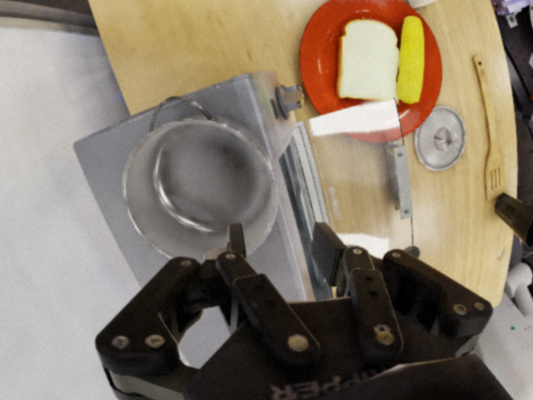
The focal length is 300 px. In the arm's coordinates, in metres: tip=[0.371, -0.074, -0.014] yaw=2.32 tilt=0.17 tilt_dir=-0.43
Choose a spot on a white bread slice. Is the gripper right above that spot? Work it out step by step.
White bread slice: pixel (358, 60)
Going straight down, the gripper lands at: (275, 205)
Gap right in the picture ~ 0.134 m
Gap up in the picture ~ 0.134 m
Picture right, in the arm's axes = (cos(yaw), sin(yaw)) = (cos(2.32), sin(2.32)) = (-0.681, 0.732)
Picture up, in the arm's axes = (-sin(yaw), cos(yaw)) = (-0.732, -0.681)
Move = gap right * picture right + gap up * picture up = 0.134 * (-0.681, 0.732) + 0.134 * (-0.732, -0.681) = (-0.189, 0.007) m
Target = tip + move = (0.371, -0.074) + (-0.189, 0.007) = (0.182, -0.067) m
Distance to move = sqrt((-0.189)**2 + 0.007**2) = 0.189 m
Lined up (within 0.02 m)? 0.189 >= 0.02, so no
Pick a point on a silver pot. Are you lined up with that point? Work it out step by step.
Silver pot: pixel (209, 170)
Going straight down, the gripper lands at: (275, 205)
Gap right in the picture ~ -0.059 m
Gap up in the picture ~ 0.007 m
Picture right, in the arm's axes = (cos(yaw), sin(yaw)) = (cos(2.32), sin(2.32)) = (-0.681, 0.732)
Picture up, in the arm's axes = (-sin(yaw), cos(yaw)) = (-0.732, -0.681)
Move = gap right * picture right + gap up * picture up = -0.059 * (-0.681, 0.732) + 0.007 * (-0.732, -0.681) = (0.035, -0.048) m
Target = tip + move = (0.371, -0.074) + (0.035, -0.048) = (0.406, -0.122) m
Distance to move = sqrt(0.035**2 + (-0.048)**2) = 0.059 m
Lined up (within 0.02 m)? 0.059 >= 0.02, so no
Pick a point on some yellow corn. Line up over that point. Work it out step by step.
Yellow corn: pixel (408, 72)
Going straight down, the gripper lands at: (275, 205)
Gap right in the picture ~ 0.216 m
Gap up in the picture ~ 0.125 m
Picture right, in the arm's axes = (cos(yaw), sin(yaw)) = (cos(2.32), sin(2.32)) = (-0.681, 0.732)
Picture up, in the arm's axes = (-sin(yaw), cos(yaw)) = (-0.732, -0.681)
Move = gap right * picture right + gap up * picture up = 0.216 * (-0.681, 0.732) + 0.125 * (-0.732, -0.681) = (-0.239, 0.073) m
Target = tip + move = (0.371, -0.074) + (-0.239, 0.073) = (0.132, -0.001) m
Distance to move = sqrt((-0.239)**2 + 0.073**2) = 0.250 m
Lined up to begin with (within 0.02 m)? 0.250 >= 0.02, so no
